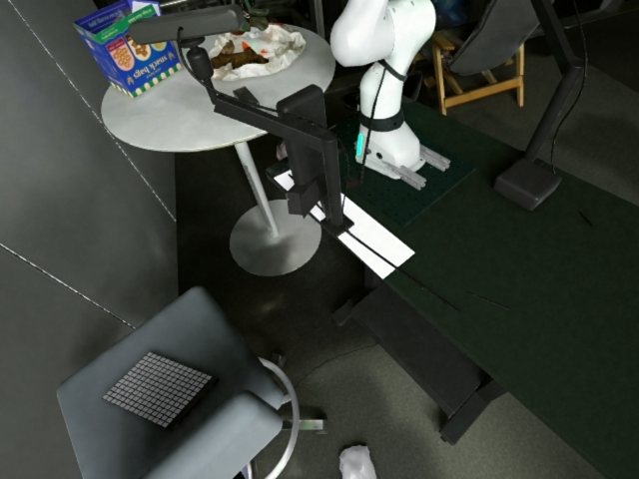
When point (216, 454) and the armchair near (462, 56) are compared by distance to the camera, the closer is point (216, 454).
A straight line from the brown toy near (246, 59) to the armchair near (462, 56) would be 68 inches long.
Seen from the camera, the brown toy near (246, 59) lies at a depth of 48 inches.
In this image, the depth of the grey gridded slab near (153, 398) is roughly 31 inches.
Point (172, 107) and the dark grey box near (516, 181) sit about 44 inches from each other.
